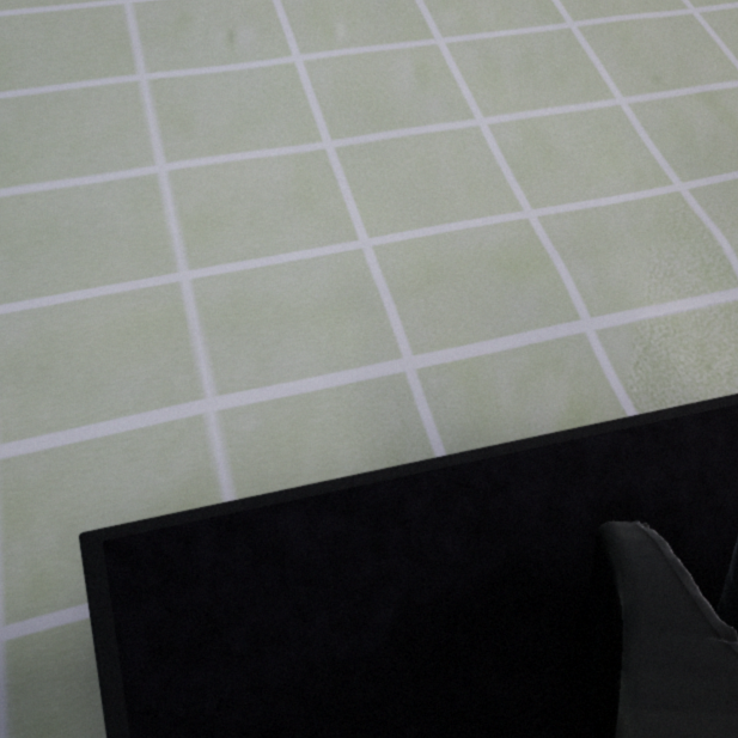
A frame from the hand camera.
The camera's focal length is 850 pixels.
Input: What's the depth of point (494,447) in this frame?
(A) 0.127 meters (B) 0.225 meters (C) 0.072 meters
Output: A
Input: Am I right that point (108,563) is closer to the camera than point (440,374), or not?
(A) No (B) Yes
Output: B
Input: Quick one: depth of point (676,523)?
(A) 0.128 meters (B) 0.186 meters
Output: A
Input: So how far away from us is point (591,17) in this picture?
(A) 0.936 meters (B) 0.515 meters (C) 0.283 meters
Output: C
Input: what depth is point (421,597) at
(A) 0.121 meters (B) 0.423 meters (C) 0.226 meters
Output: A
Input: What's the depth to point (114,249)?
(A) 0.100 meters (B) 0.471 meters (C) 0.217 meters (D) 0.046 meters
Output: C
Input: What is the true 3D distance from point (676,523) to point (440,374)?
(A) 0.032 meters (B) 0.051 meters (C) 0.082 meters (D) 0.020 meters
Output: C
